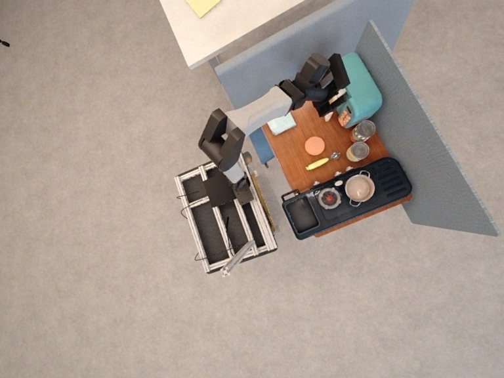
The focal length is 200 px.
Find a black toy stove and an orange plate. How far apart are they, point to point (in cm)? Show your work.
Black toy stove: pixel (317, 205), depth ≈ 79.2 cm
Orange plate: pixel (311, 146), depth ≈ 85.1 cm
Offset in the image plane ≈ 24.6 cm
Depth offset = 85.1 − 79.2 = 5.9 cm
Distance = √(offset in the image plane² + depth offset²) = √(24.6² + 5.9²) = 25.3 cm
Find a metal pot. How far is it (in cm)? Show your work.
Pixel: (363, 189)
Opposite edges: (352, 176), (366, 200)
Apparent size = √((366 − 352)² + (200 − 176)²) = 28 px
Real size ≈ 9.9 cm
Distance = focal length × real size ÷ apparent size = 200 × 9.9 ÷ 28 = 70.7 cm
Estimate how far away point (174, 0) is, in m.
0.991
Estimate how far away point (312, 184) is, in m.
0.844
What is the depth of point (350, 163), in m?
0.825
